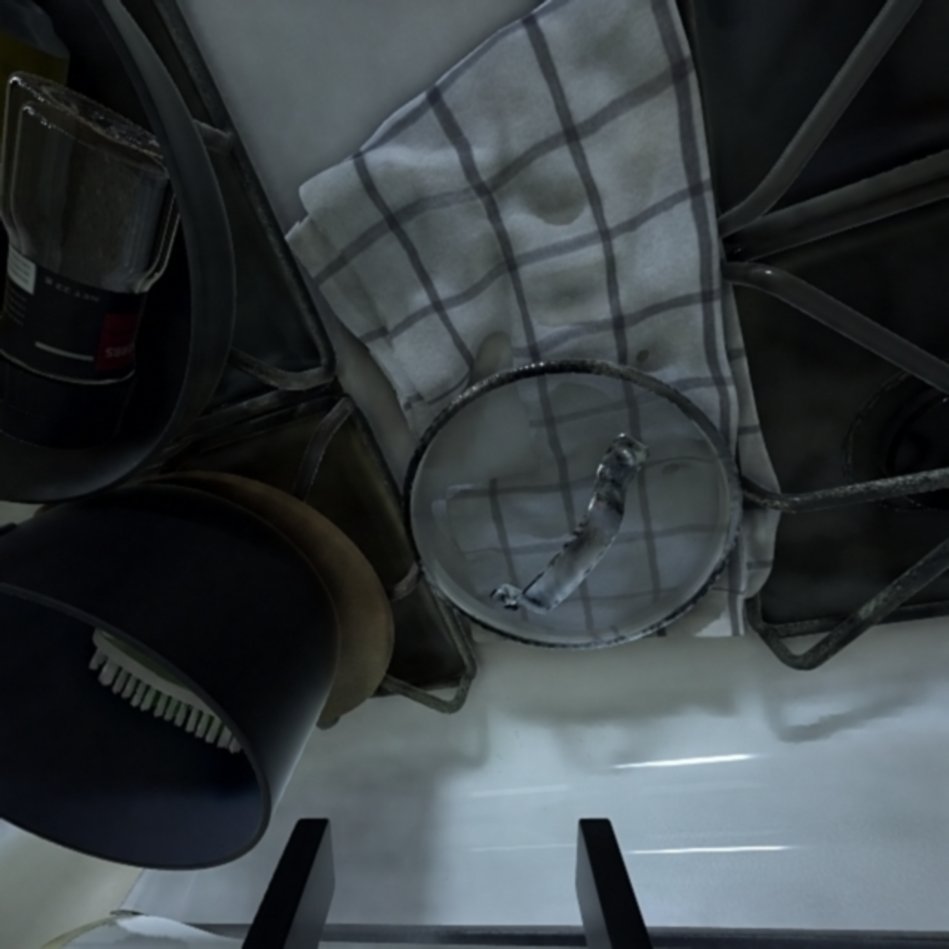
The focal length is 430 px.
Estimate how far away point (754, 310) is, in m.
0.197
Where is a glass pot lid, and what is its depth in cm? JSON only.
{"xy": [613, 455], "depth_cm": 19.0}
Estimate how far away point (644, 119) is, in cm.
15.7
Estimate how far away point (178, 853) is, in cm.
19.7
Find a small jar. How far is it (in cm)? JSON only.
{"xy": [65, 288], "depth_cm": 14.1}
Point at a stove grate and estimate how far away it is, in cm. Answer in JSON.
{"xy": [318, 405], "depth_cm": 22.8}
